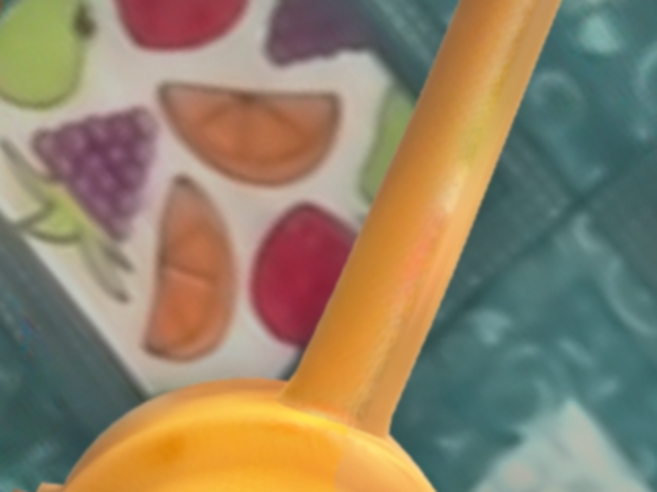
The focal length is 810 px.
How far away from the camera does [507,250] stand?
0.524 feet

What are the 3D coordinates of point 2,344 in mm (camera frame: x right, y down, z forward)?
(-64, 19, 152)

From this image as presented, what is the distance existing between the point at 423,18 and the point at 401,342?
8.0cm

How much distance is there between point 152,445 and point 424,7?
0.331 feet

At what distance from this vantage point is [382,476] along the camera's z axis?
3.63 inches

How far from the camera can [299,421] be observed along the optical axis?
3.68 inches

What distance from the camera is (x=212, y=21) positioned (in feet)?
0.498

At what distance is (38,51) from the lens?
0.149m

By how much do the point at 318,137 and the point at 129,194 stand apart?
0.038 m

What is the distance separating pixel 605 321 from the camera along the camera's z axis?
0.162m

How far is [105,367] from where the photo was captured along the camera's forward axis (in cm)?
15.4

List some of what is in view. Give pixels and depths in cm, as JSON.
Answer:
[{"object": "orange pipe threader", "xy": [167, 465], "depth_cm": 8.9}]

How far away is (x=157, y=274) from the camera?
0.505 feet

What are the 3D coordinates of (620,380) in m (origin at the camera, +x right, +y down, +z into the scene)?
(0.056, 0.026, 0.163)

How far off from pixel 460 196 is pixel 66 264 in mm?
87
